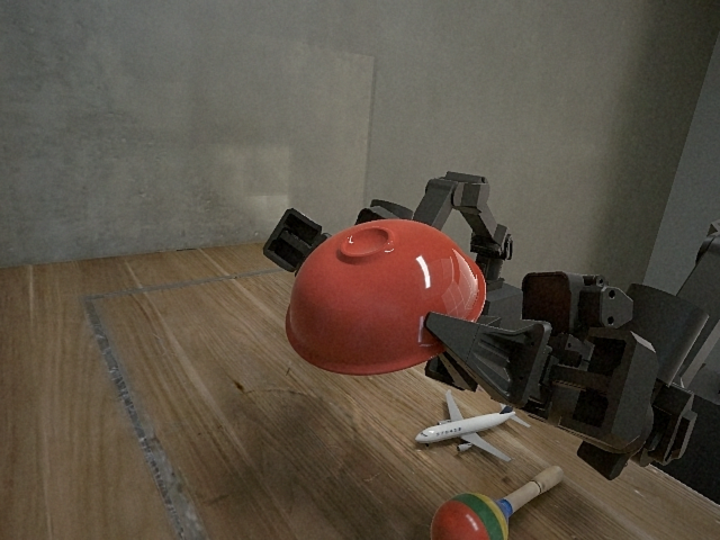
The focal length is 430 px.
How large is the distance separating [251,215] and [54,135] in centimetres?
45.0

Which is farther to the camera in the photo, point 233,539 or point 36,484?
point 36,484

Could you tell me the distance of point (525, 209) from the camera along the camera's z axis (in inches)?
73.42

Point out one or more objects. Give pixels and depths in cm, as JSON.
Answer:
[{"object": "colorful maraca", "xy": [457, 510], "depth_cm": 35.8}, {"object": "red bowl", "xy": [339, 315], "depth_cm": 29.5}, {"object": "white toy airplane", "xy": [471, 437], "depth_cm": 51.1}]

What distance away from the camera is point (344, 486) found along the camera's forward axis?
17.30 inches

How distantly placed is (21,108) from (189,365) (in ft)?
2.086

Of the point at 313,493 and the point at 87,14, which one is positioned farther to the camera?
the point at 87,14

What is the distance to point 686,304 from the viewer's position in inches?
12.59

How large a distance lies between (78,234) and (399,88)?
0.943m

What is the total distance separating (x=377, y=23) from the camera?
1200 millimetres

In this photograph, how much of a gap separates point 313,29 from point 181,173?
49.4cm

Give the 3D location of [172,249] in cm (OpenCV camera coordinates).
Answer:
(-46.1, -5.1, 106.9)

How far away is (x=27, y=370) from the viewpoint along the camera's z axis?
57.1cm

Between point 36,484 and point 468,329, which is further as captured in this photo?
point 36,484

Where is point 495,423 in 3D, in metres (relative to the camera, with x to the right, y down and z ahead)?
(0.165, 0.187, 0.529)

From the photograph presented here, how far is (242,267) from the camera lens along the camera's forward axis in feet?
3.295

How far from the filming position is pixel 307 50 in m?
1.111

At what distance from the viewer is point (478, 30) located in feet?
4.643
